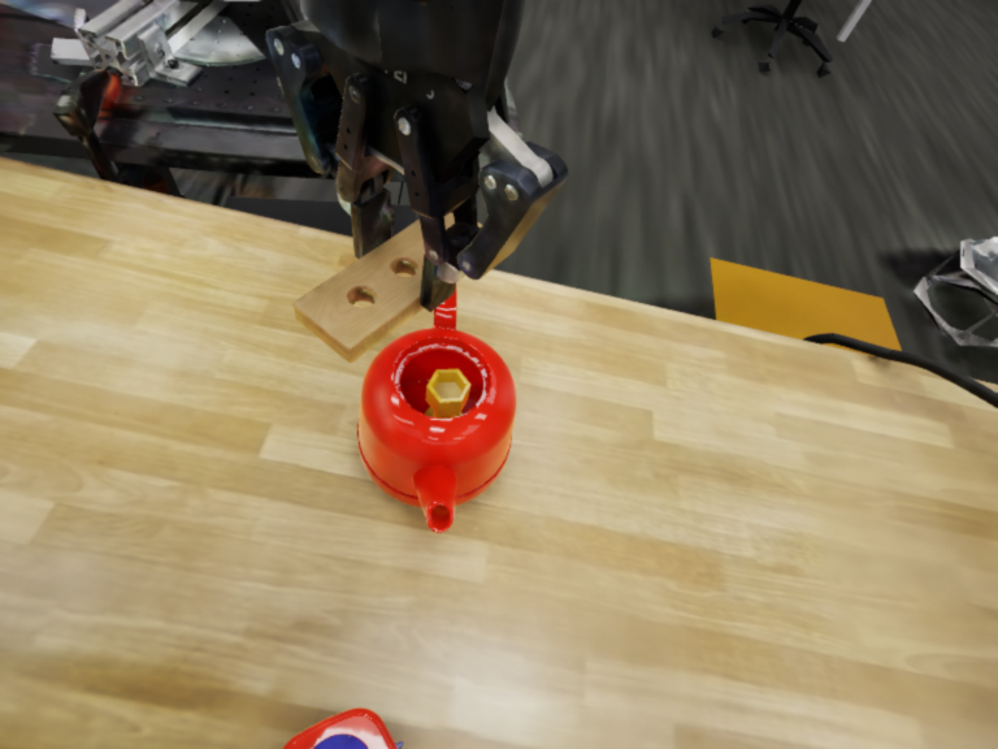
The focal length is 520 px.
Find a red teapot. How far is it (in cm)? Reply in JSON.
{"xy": [421, 477], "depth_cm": 29.7}
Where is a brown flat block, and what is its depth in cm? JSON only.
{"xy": [400, 252], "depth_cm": 28.1}
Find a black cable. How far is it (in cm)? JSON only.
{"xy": [959, 380], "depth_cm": 46.0}
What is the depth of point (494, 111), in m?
0.188
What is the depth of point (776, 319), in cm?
158.7
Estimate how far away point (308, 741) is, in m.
0.253
